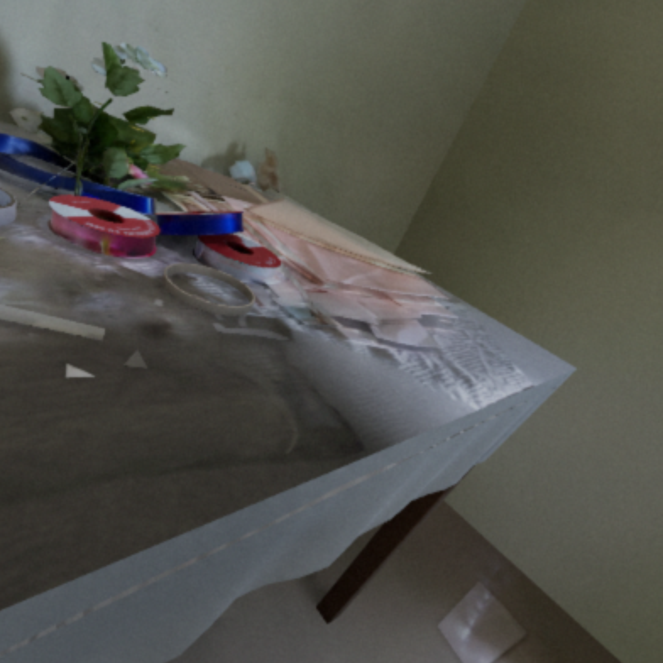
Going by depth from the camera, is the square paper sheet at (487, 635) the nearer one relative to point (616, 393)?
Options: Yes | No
Yes
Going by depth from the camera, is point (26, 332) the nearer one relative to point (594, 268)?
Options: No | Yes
Yes
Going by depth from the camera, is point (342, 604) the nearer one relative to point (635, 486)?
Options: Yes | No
Yes
